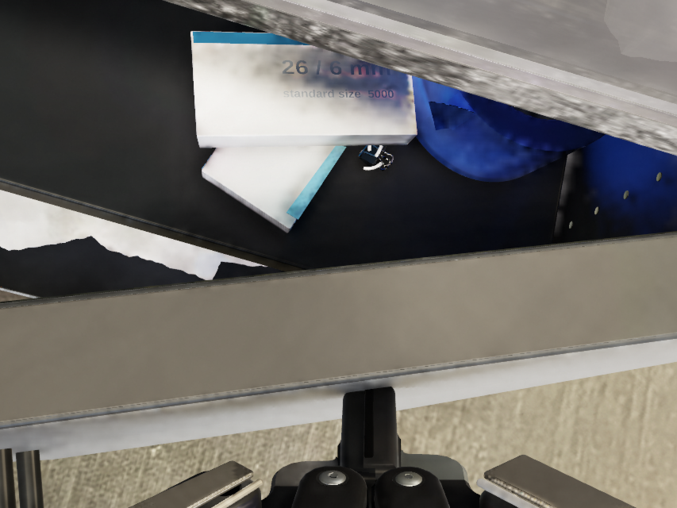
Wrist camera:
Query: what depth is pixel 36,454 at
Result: Around 337 mm
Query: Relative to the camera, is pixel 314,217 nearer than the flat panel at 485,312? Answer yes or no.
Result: No
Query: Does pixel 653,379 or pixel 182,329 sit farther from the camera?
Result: Pixel 653,379
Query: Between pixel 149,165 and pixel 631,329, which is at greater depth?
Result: Pixel 149,165
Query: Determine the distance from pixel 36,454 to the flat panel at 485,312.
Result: Around 221 mm
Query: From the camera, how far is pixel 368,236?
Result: Around 522 mm
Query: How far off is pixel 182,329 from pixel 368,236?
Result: Around 369 mm
